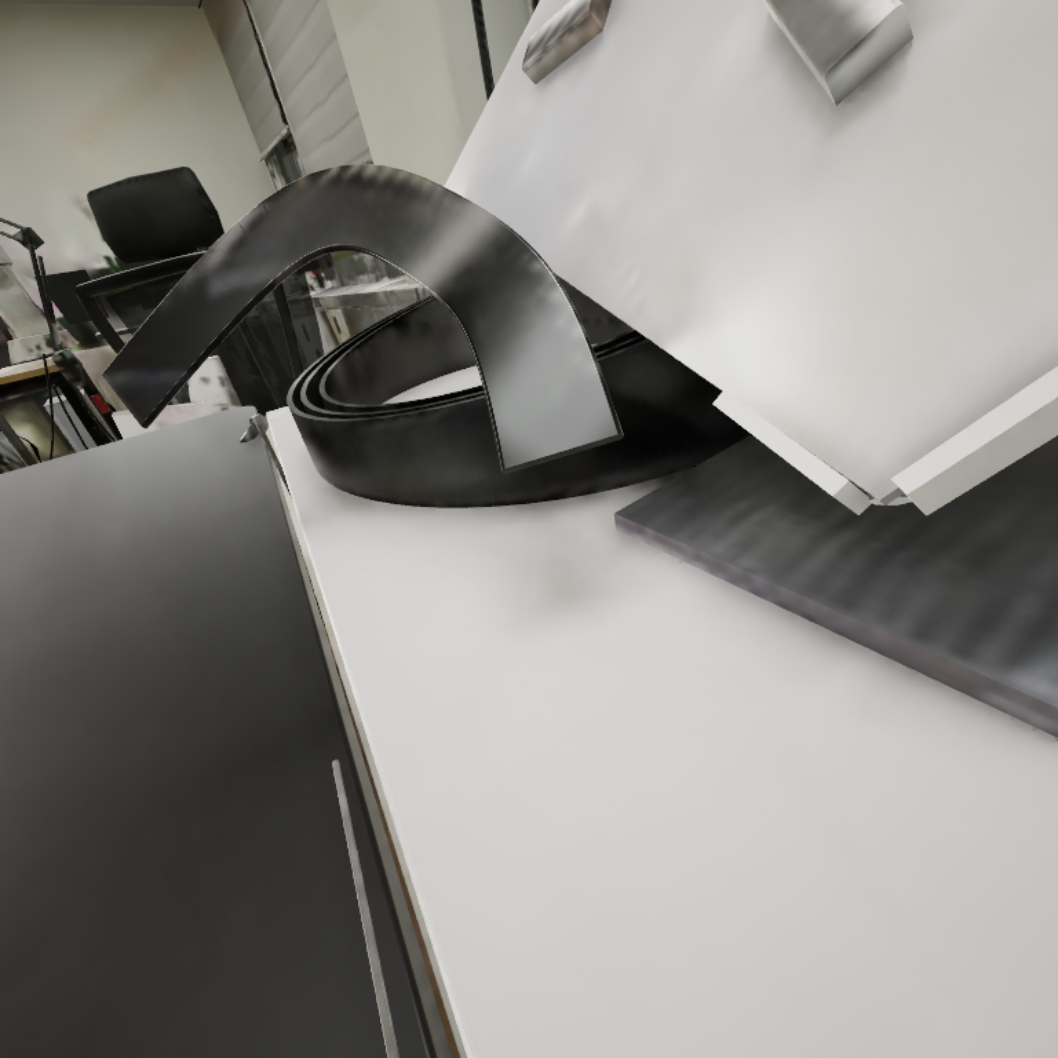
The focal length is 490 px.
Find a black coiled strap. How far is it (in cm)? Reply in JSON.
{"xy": [660, 423], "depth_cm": 14.1}
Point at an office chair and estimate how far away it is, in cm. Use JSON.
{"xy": [119, 208], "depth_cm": 103.4}
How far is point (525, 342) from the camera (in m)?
0.10
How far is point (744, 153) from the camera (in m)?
0.10
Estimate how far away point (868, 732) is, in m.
0.07
